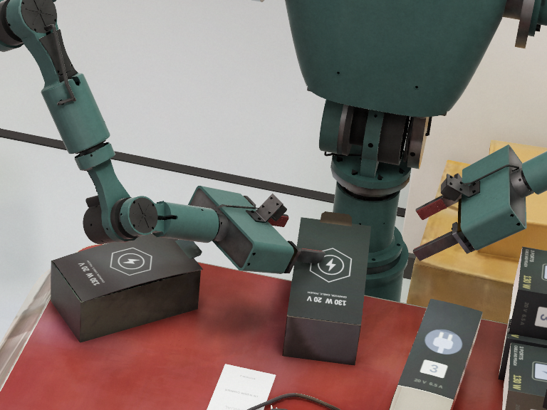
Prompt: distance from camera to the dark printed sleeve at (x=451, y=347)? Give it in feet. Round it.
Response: From the lens, the dark printed sleeve at (x=451, y=347) is about 7 feet away.

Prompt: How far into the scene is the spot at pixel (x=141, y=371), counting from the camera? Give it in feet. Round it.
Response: From the lens, the spot at pixel (x=141, y=371) is about 7 feet away.

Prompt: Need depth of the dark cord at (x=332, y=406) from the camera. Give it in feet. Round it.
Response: The distance between the lens and the dark cord at (x=332, y=406) is 7 feet.

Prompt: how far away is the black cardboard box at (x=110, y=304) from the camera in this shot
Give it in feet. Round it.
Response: The black cardboard box at (x=110, y=304) lies at roughly 7 feet from the camera.

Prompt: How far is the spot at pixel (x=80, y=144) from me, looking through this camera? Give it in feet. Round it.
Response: Along the camera's viewing axis, the spot at pixel (x=80, y=144) is 7 feet out.

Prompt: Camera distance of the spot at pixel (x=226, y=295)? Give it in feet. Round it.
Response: In camera coordinates, the spot at pixel (x=226, y=295) has a depth of 8 feet.

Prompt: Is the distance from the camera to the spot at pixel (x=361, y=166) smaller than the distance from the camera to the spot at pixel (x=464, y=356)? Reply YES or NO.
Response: NO

